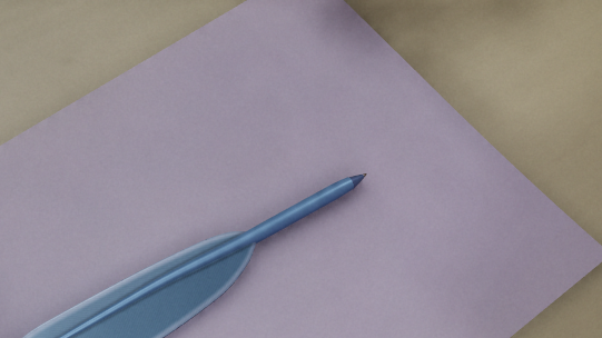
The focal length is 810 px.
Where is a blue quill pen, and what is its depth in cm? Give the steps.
Pixel: (139, 298)
Edge pixels: (159, 261), (192, 317)
Span in pixels = √((192 − 159)² + (317 − 261)²) = 65 px
Real span ≈ 2.7 cm
Depth = focal length × real span ÷ span in pixels = 810 × 2.7 ÷ 65 = 33.6 cm
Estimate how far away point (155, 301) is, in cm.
31.6
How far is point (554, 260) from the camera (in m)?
0.339
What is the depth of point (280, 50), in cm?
37.6
